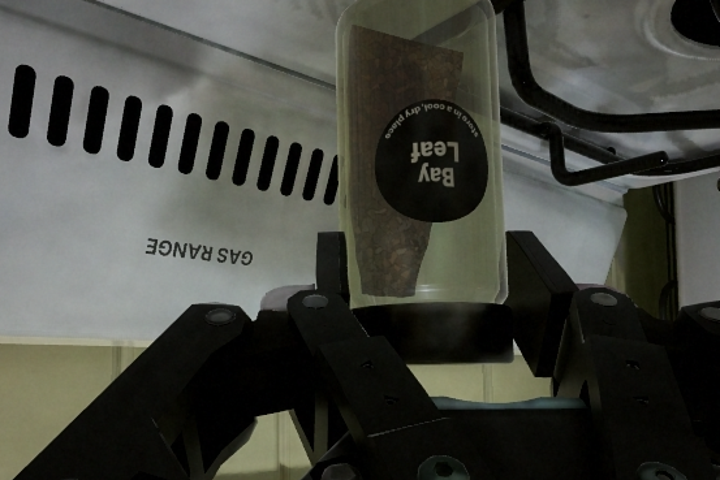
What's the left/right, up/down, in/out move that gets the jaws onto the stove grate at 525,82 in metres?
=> right by 0.038 m, up by 0.038 m, forward by 0.053 m
